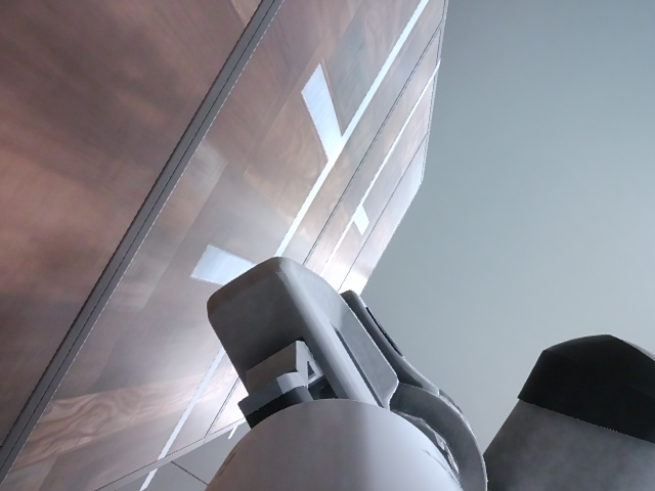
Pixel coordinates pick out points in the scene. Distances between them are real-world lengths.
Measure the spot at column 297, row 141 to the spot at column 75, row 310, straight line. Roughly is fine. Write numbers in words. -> Twenty-four centimetres.
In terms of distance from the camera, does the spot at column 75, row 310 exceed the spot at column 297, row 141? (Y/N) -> N.
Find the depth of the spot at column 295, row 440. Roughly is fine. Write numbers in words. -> Ten centimetres.
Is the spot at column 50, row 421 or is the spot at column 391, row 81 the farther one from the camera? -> The spot at column 391, row 81.
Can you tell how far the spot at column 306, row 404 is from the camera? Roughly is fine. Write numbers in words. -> Thirteen centimetres.
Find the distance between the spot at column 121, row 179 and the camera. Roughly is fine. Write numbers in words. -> Twenty-nine centimetres.
